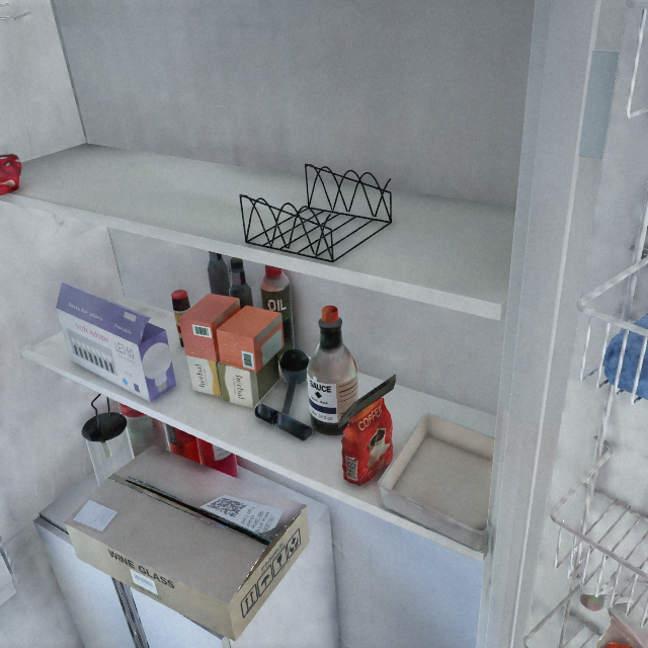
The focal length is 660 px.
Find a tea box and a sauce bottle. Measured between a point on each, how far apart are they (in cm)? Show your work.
Tea box: pixel (238, 389), depth ≈ 121.5 cm
Sauce bottle: pixel (328, 382), depth ≈ 108.6 cm
Offset across the image ≈ 16.8 cm
Depth offset = 121.5 - 108.6 = 12.9 cm
Total distance = √(offset across the image² + depth offset²) = √(16.8² + 12.9²) = 21.2 cm
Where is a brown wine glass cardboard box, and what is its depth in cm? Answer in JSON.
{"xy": [234, 558], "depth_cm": 129.1}
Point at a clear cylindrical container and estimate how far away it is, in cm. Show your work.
Location: (112, 425)
Opposite edges: (87, 444), (127, 430)
Size in pixels = √((127 - 87)² + (444 - 430)²) = 42 px
True size ≈ 9.8 cm
Distance = focal length · true size / size in pixels = 660 · 9.8 / 42 = 154.0 cm
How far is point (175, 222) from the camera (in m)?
1.005
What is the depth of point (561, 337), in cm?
69.6
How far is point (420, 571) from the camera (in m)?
1.482
